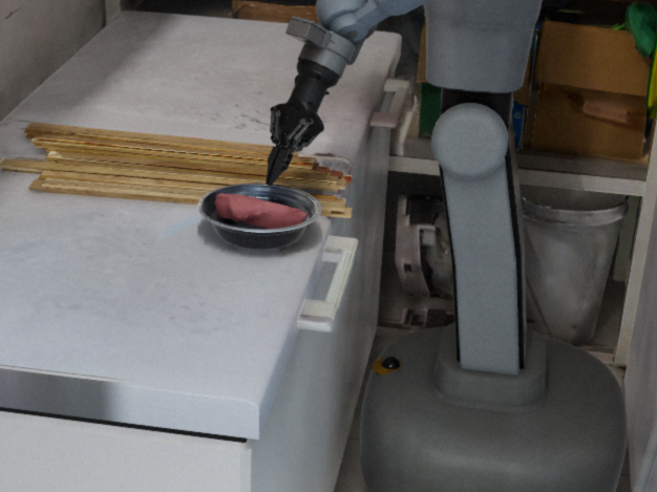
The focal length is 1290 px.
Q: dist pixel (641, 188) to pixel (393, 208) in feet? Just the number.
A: 3.0
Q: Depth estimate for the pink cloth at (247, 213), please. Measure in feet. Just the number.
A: 6.6
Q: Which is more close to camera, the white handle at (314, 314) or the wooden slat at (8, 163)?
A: white handle
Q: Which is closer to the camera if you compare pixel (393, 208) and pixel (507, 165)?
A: pixel (507, 165)
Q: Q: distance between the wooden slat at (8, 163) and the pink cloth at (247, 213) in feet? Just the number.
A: 1.6
